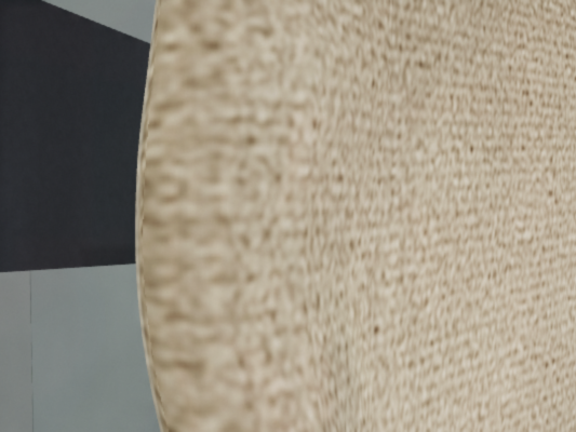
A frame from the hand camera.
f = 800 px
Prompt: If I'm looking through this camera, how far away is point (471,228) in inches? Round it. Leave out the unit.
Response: 6

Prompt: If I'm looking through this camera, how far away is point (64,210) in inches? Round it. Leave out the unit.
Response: 17

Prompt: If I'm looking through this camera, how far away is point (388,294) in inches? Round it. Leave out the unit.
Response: 5

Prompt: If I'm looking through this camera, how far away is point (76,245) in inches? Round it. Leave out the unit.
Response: 17

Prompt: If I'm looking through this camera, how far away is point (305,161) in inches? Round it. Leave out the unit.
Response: 4

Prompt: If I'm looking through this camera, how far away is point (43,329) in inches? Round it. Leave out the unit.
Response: 54

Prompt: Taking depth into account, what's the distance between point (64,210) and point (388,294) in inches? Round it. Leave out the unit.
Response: 13

